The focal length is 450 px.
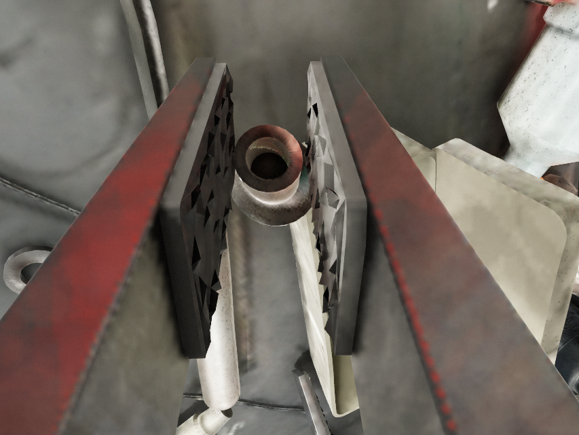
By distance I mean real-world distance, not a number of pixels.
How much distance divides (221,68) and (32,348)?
6.4cm

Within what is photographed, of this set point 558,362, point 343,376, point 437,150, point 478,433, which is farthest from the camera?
point 558,362

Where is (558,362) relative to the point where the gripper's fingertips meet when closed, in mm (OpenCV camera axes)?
(224, 139, 279)

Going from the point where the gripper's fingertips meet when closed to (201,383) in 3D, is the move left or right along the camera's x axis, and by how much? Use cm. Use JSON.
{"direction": "left", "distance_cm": 4.6}

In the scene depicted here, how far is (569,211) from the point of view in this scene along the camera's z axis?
0.143 m

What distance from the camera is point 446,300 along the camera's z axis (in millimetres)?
30

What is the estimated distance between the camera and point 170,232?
0.141 feet

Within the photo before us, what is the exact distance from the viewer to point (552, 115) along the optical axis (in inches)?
8.21

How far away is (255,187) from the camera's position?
0.267 feet

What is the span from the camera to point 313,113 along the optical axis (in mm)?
69

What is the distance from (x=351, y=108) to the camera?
6.1 centimetres

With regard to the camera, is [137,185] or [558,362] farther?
[558,362]

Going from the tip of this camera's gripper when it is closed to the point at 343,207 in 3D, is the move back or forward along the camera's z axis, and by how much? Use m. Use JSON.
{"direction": "back", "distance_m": 0.047}

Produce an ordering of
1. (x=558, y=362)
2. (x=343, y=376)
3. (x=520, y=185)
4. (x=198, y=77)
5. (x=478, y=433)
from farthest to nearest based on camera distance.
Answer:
(x=558, y=362) > (x=343, y=376) > (x=520, y=185) > (x=198, y=77) > (x=478, y=433)

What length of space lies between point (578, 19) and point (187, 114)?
20.1 cm

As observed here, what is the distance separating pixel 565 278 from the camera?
15.6 centimetres

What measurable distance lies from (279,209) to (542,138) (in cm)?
17.0

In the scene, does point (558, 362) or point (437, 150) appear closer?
point (437, 150)

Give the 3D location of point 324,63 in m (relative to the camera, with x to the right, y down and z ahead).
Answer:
(0.006, -0.028, 0.080)

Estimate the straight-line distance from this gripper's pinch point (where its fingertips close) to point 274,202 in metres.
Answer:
0.018

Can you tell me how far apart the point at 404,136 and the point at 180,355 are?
0.171 m

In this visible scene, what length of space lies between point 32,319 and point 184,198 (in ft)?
0.062

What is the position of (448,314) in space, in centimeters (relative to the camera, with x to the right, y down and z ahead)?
(1.0, 0.6, 2.9)

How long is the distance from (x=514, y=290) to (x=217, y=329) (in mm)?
133

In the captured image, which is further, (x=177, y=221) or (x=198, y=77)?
(x=198, y=77)

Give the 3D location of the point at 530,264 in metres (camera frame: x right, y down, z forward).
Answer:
(0.086, 0.017, 0.161)

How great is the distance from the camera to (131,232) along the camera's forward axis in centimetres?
3.7
